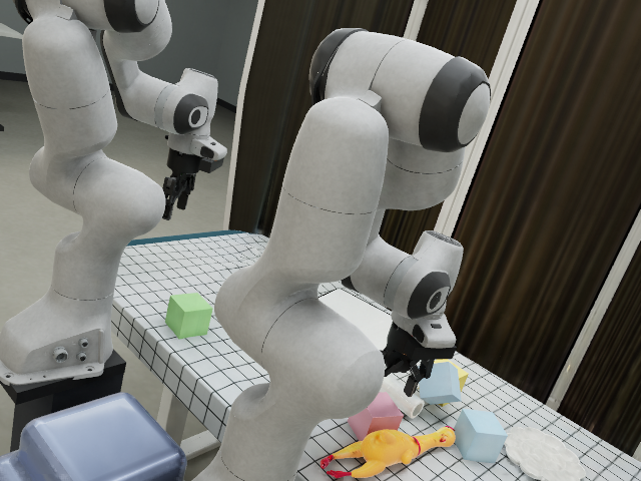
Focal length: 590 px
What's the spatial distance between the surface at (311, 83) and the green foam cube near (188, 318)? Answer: Roughly 74 cm.
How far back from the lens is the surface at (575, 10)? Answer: Roughly 150 cm.
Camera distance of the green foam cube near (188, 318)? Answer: Roughly 129 cm.
